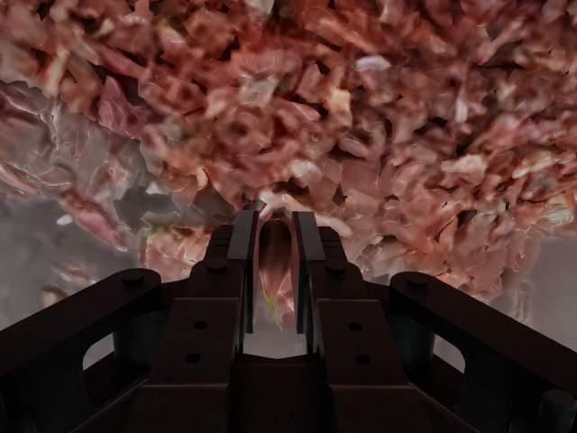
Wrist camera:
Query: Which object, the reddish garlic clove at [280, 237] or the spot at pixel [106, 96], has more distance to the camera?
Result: The spot at pixel [106, 96]
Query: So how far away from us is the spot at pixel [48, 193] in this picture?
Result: Roughly 23.6 cm
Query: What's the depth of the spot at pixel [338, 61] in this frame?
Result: Roughly 20.3 cm
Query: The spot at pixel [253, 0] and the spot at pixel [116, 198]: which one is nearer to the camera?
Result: The spot at pixel [253, 0]
